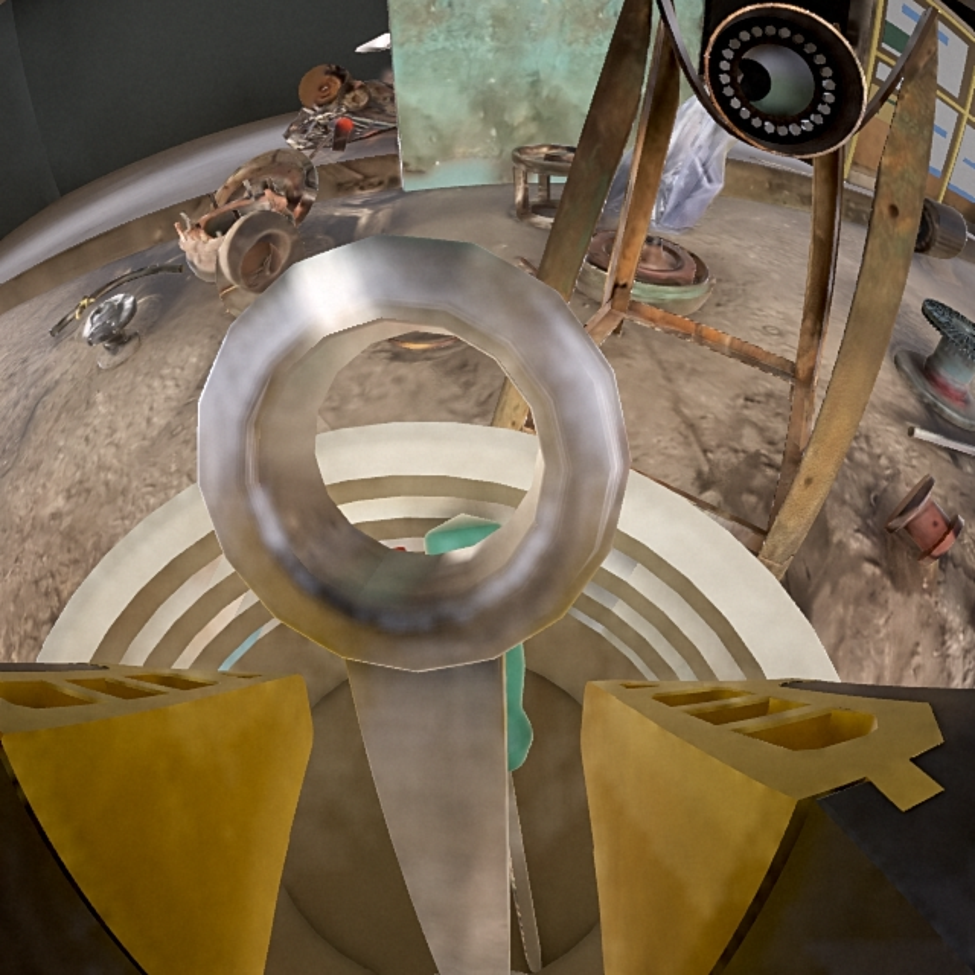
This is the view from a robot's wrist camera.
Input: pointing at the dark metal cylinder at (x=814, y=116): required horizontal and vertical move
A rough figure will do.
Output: 21cm right and 26cm up in the tool frame.
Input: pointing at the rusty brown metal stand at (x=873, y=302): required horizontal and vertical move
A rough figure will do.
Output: 26cm right and 14cm up in the tool frame.
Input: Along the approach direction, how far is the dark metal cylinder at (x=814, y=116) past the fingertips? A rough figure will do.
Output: About 14cm, forward only.
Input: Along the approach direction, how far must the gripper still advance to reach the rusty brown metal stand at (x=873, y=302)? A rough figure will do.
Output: Roughly 17cm.
